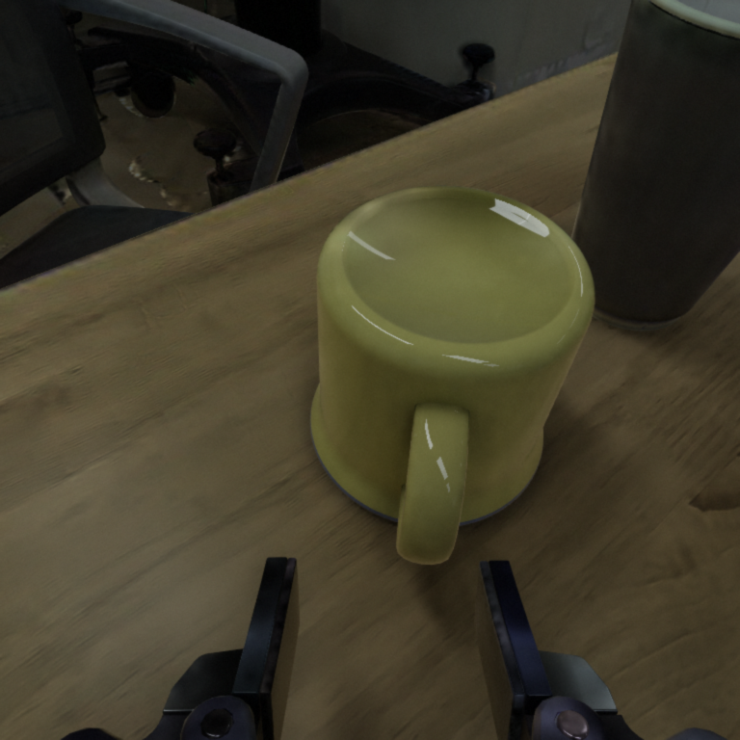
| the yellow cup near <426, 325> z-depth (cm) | 15.6 |
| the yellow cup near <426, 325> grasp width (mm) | 76 |
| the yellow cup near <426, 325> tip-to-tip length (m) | 0.120 |
